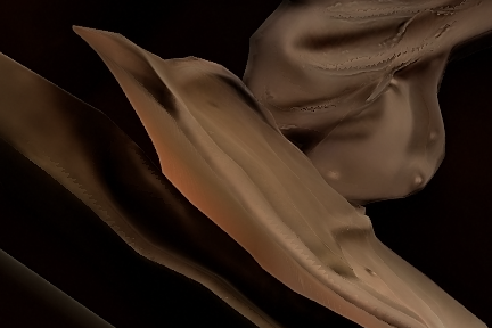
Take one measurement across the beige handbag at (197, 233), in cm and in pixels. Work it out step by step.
True size ≈ 18.5 cm
Edges: (130, 303), (289, 141)
Apparent size = √((289 - 130)² + (303 - 141)²) = 227 px
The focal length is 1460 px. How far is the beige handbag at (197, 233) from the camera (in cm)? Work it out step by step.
Distance from the camera = focal length × true size / apparent size = 1460 × 18.5 / 227 = 119.0 cm
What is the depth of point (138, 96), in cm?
106.8
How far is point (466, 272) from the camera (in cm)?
121.1
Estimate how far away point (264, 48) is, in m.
1.202
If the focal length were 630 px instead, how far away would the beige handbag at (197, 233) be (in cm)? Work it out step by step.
Distance from the camera = focal length × true size / apparent size = 630 × 18.5 / 227 = 51.3 cm
